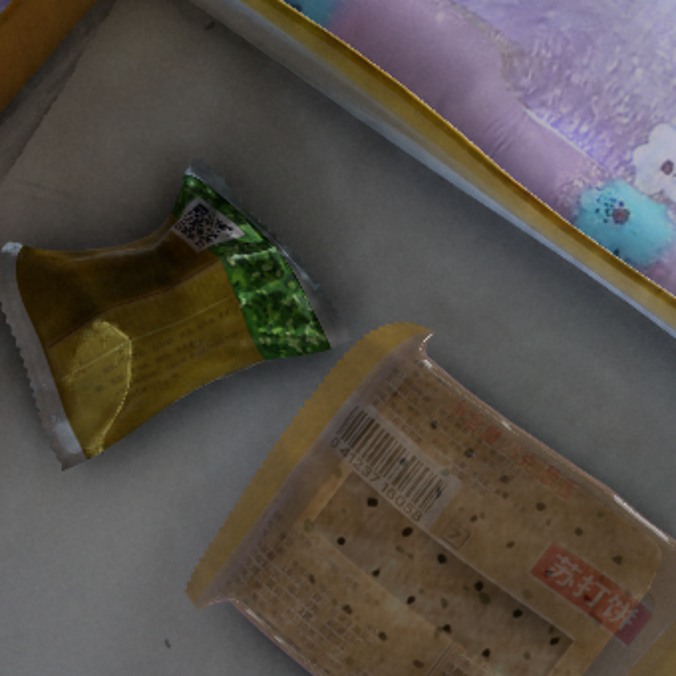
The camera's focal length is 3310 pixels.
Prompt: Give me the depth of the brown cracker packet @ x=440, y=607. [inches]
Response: Estimated at 27.6 inches.

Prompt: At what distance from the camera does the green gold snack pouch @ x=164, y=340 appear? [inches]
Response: Somewhere near 28.1 inches.

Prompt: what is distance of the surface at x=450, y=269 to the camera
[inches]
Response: It's about 29.1 inches away.

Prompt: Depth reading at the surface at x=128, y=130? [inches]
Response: Looks like 29.5 inches.

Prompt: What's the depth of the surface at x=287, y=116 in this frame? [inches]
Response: The camera is 29.5 inches from the surface at x=287, y=116.

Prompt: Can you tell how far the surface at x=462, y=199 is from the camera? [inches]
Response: It's roughly 29.3 inches from the lens.

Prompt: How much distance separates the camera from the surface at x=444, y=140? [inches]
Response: Approximately 27.9 inches.

